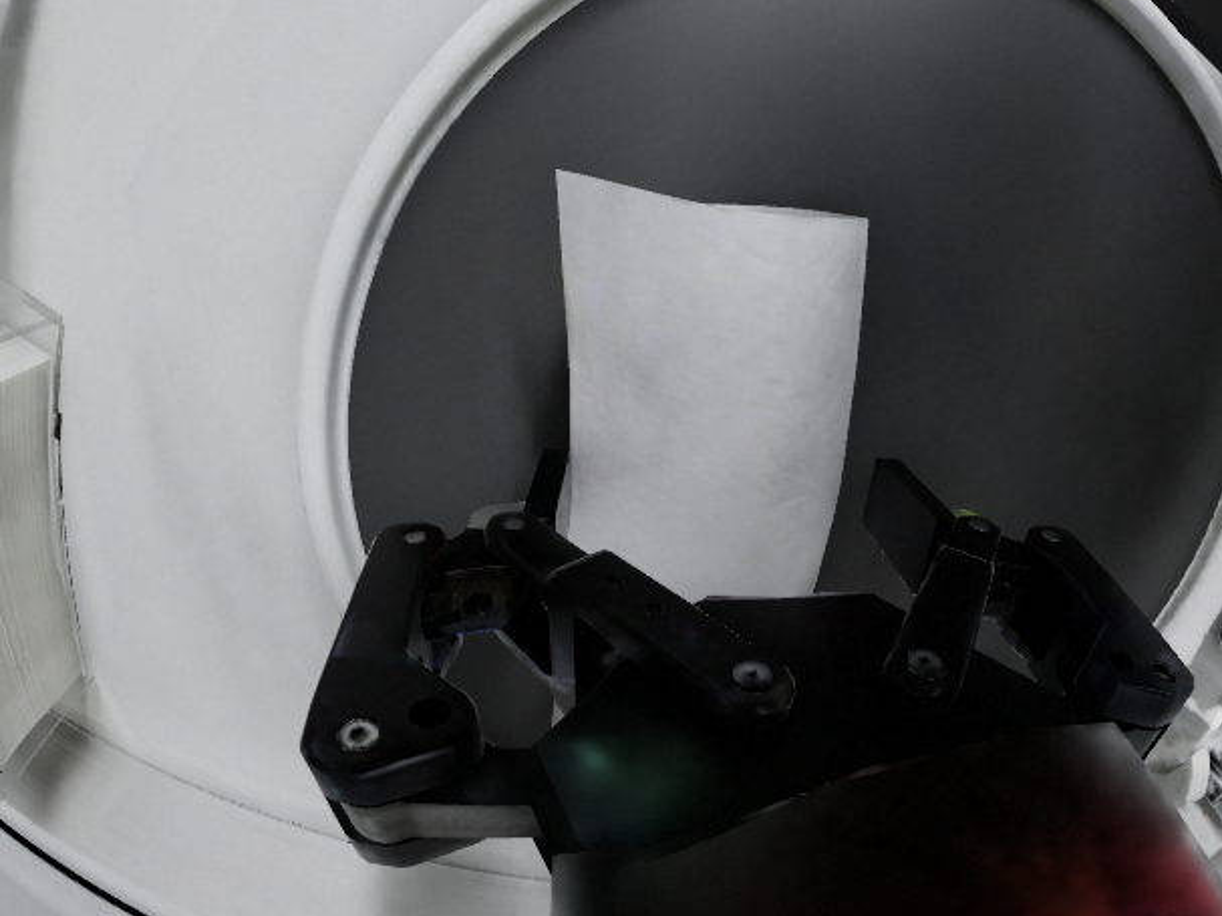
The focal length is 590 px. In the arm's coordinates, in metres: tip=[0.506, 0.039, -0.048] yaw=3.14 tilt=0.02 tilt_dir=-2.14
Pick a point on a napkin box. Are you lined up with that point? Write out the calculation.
Napkin box: pixel (41, 355)
Going straight down, the gripper lands at: (711, 445)
Error right in the picture: about -0.292 m
Error up in the picture: about 0.033 m
Picture right, in the arm's axes = (cos(yaw), sin(yaw)) = (cos(3.14), sin(3.14)) = (-1.000, 0.002)
Picture up, in the arm's axes = (-sin(yaw), cos(yaw)) = (-0.002, -1.000)
Move = error right * picture right + error up * picture up = -0.292 * (-1.000, 0.002) + 0.033 * (-0.002, -1.000) = (0.292, -0.034) m
Target = tip + move = (0.506, 0.039) + (0.292, -0.034) = (0.798, 0.005) m
Distance to move = sqrt(0.292^2 + (-0.034)^2) = 0.294 m
Lined up (within 0.02 m)? 0.294 >= 0.02, so no
